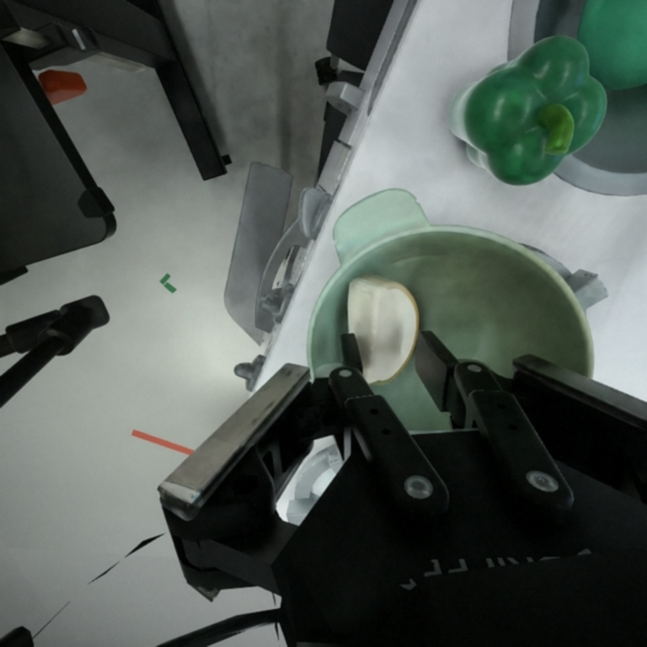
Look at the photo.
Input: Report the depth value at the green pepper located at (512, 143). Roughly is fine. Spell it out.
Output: Five inches
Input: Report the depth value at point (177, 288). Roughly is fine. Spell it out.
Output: Forty-seven inches
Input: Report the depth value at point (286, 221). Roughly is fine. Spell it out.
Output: Forty-two inches
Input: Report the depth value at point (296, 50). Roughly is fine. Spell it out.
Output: Thirty-four inches
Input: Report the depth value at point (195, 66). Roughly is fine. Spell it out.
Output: Thirty-five inches
